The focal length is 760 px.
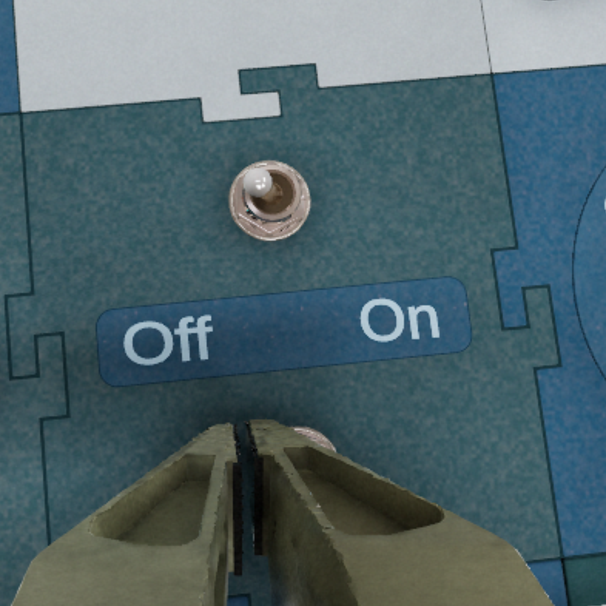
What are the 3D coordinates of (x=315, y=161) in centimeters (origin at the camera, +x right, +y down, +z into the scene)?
(0.3, -3.0, 15.8)

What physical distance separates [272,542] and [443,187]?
81 mm

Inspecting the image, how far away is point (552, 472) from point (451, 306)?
1.52 inches

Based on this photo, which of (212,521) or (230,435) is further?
(230,435)

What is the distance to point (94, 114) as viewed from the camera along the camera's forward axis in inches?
6.02

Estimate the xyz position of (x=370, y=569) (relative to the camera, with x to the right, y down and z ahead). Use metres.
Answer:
(0.007, 0.029, 0.084)

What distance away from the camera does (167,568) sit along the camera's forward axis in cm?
8.2

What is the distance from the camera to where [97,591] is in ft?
0.258

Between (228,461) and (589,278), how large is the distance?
88 millimetres

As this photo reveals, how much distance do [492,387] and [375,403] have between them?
2.4cm

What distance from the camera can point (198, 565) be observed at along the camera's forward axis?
8.3 cm

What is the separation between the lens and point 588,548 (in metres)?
0.158

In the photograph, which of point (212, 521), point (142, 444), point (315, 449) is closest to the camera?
point (212, 521)

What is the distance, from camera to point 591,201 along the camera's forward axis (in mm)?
164

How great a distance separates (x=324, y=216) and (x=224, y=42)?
4.3cm

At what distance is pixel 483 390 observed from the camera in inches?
6.22

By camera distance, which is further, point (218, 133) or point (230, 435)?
point (218, 133)

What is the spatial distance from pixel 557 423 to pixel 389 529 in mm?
66

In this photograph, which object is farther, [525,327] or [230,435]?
[525,327]

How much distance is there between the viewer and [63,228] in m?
0.150

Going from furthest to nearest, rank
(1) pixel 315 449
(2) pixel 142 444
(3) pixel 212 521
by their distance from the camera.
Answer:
(2) pixel 142 444 > (1) pixel 315 449 > (3) pixel 212 521

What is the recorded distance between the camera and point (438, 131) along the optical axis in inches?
6.35

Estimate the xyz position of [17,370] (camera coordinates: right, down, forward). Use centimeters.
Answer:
(-5.7, 1.4, 14.7)
